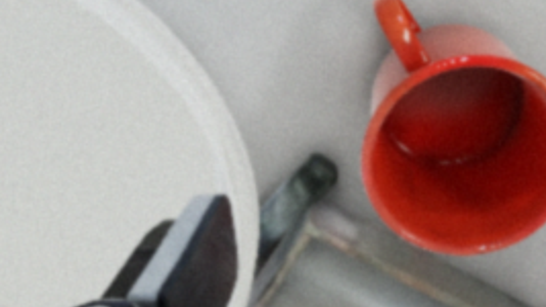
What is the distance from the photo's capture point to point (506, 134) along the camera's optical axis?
319 mm

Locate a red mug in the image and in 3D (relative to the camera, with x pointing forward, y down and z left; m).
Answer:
[499, 121], at (0.318, -0.017, -0.121)

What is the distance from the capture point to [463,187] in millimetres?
308

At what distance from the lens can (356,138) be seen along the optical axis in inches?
13.23

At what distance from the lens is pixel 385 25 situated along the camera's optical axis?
0.820 feet

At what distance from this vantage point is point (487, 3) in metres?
0.30

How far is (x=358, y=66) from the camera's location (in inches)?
12.57

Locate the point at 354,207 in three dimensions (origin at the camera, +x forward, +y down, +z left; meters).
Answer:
(0.354, 0.031, -0.047)

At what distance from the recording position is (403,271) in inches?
12.85

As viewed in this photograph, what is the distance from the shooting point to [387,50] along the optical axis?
0.31 meters

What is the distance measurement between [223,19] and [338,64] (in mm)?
60

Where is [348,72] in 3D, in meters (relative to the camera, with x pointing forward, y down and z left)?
(0.322, -0.042, -0.040)

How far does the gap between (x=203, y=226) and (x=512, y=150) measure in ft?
0.75
